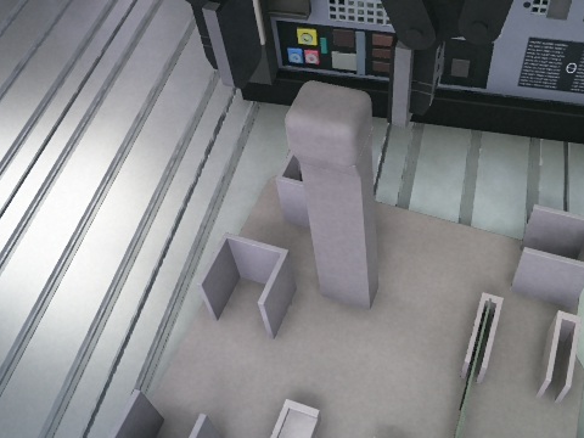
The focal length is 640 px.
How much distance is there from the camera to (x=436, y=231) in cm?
38.2

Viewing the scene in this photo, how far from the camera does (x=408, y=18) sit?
0.18 meters

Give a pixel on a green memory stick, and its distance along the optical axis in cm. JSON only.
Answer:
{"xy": [464, 405], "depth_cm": 29.5}

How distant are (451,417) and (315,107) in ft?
0.57

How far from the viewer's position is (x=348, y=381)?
1.097 feet

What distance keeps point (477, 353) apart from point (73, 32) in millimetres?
422

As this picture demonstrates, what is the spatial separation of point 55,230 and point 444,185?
25.4 centimetres

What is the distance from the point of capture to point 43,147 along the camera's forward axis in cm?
47.1

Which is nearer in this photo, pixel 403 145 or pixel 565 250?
pixel 565 250

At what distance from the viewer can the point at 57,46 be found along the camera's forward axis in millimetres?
534

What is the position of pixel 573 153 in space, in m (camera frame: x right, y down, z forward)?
(0.187, -0.043, 0.414)

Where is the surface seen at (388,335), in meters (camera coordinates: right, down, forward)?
(0.053, 0.064, 0.347)

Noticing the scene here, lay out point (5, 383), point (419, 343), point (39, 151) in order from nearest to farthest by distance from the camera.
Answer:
1. point (419, 343)
2. point (5, 383)
3. point (39, 151)

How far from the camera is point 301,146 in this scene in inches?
9.94

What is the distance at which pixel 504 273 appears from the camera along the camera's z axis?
361 millimetres

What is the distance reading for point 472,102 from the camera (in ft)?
1.36

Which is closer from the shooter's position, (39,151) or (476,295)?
(476,295)

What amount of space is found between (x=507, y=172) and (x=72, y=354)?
28.9cm
